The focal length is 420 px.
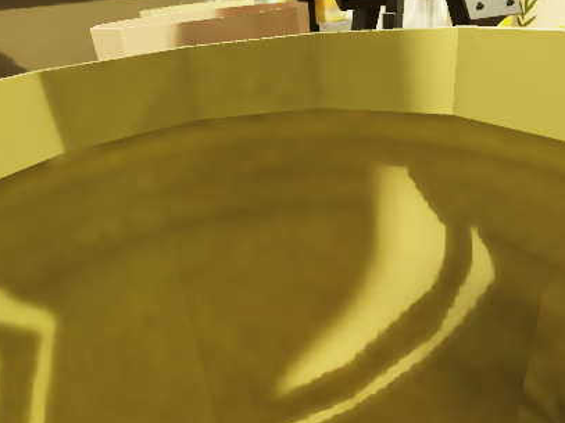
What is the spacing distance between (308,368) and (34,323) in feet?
0.22

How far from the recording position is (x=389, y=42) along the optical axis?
60mm

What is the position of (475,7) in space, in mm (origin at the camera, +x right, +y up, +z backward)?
(93, 99, -197)

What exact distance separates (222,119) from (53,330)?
0.159ft

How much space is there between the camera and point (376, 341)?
102 mm

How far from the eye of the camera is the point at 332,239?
0.301 ft

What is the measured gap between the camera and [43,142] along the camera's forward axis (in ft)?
0.20

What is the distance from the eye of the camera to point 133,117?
0.216 feet

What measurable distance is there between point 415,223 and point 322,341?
42 mm

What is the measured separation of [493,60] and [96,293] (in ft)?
0.25

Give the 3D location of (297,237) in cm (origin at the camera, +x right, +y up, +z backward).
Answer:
(0.3, -0.6, -9.3)

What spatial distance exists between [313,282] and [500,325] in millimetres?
39

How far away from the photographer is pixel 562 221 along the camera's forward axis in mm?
64

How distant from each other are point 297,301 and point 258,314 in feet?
0.03

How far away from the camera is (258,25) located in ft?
0.44

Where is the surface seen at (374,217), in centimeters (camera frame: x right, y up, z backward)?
(1.9, -0.1, -8.8)

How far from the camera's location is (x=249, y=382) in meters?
0.11

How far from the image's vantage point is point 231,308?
101 mm
